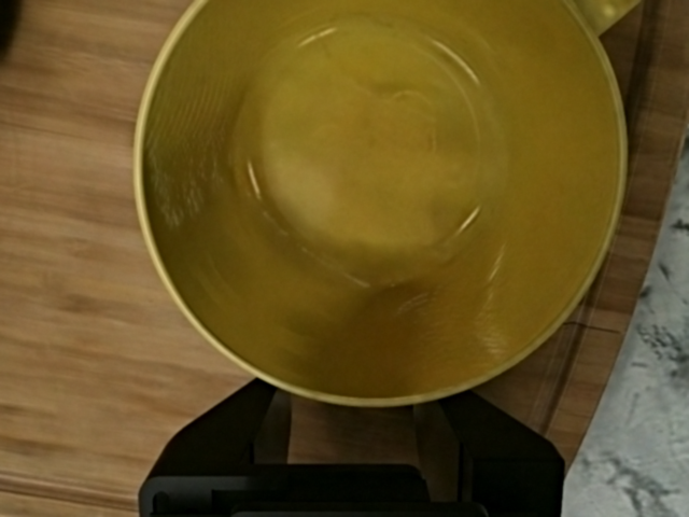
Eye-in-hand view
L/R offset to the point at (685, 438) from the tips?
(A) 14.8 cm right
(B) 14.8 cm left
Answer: (A) 14.8 cm right
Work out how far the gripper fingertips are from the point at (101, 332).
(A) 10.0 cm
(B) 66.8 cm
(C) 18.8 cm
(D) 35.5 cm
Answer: (A) 10.0 cm
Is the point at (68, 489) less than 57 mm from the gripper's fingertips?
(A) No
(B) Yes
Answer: (A) No
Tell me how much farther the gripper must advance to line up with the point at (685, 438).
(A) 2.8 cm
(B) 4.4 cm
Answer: (B) 4.4 cm
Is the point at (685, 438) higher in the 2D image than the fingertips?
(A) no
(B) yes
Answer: (A) no
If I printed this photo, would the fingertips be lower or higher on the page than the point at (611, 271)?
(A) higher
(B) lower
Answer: (B) lower
